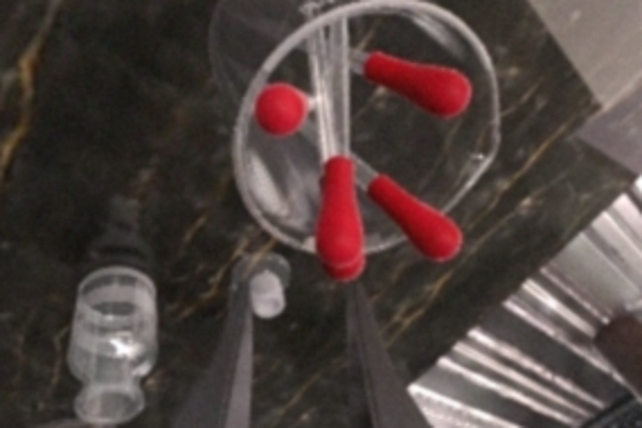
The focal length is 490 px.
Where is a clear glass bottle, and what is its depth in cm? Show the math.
Location: (104, 293)
Endpoints: (111, 268), (111, 425)
Apparent size = 425 - 268 = 157 px
True size: about 8.5 cm
Depth = focal length * true size / apparent size = 490 * 8.5 / 157 = 26.5 cm
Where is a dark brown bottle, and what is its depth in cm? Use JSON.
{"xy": [640, 348], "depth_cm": 43.1}
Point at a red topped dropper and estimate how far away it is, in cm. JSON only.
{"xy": [336, 210], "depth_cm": 14.1}
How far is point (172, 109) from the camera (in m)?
0.24
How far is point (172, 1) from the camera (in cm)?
21.1
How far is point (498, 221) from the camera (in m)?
0.34
